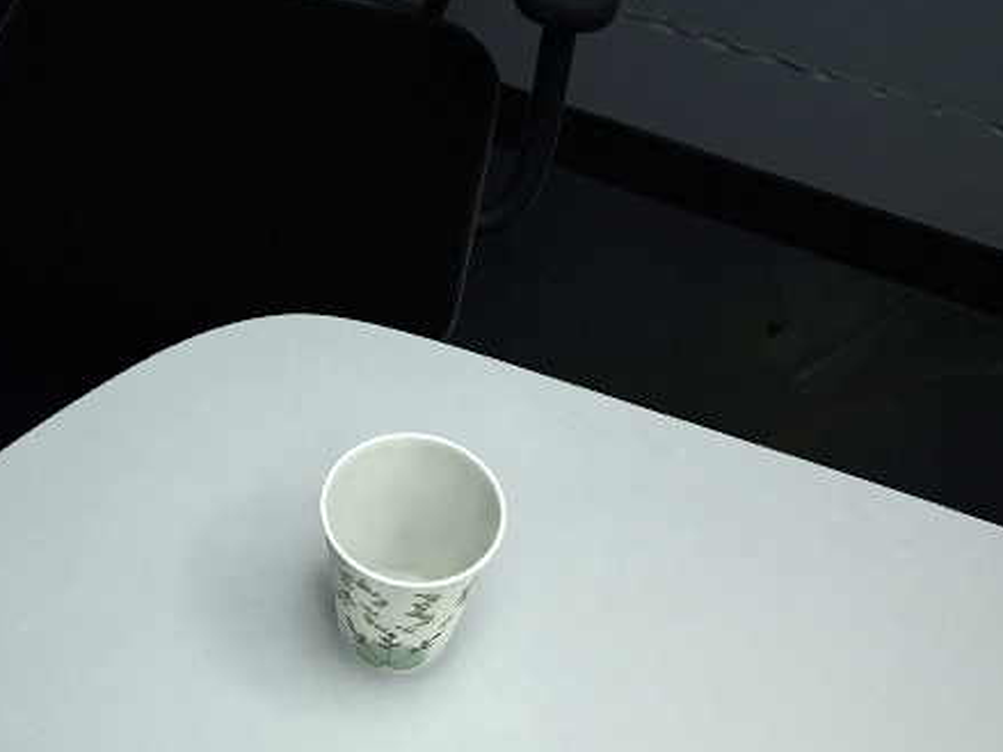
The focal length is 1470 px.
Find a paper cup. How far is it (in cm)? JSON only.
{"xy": [398, 593], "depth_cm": 67.1}
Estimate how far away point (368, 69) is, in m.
1.404
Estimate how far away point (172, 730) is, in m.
0.725
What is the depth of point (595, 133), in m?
2.005
